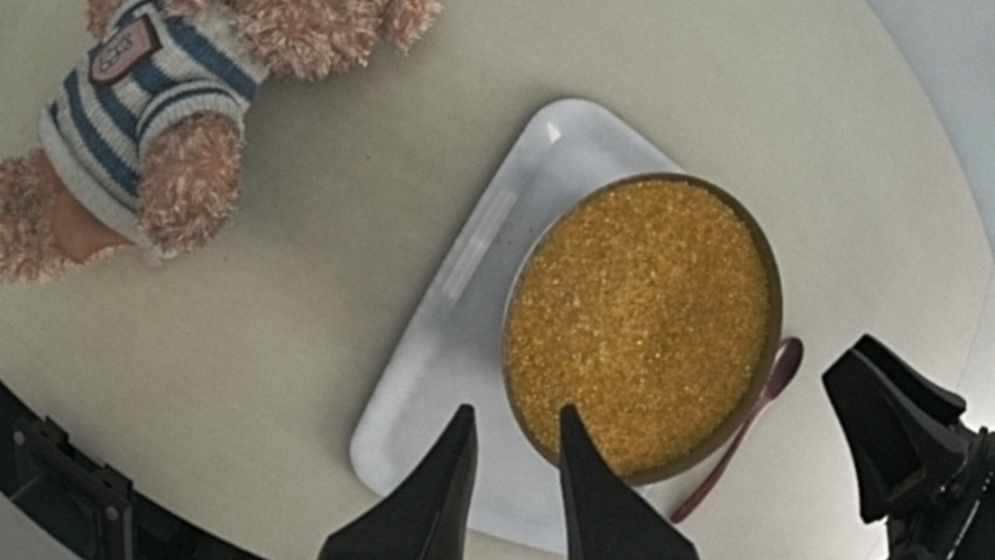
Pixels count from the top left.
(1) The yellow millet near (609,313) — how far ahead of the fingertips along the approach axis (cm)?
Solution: 5.9 cm
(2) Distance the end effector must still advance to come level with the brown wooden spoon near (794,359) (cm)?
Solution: 14.3 cm
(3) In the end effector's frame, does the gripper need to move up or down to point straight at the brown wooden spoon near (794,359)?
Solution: Down
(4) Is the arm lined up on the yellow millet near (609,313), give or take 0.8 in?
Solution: No
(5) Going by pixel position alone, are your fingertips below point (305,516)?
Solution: No
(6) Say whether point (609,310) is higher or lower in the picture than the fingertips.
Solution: Higher
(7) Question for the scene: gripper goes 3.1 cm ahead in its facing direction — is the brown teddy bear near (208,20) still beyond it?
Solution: Yes
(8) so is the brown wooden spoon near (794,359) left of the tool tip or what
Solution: No
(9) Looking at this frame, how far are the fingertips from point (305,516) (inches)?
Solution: 8.2 in
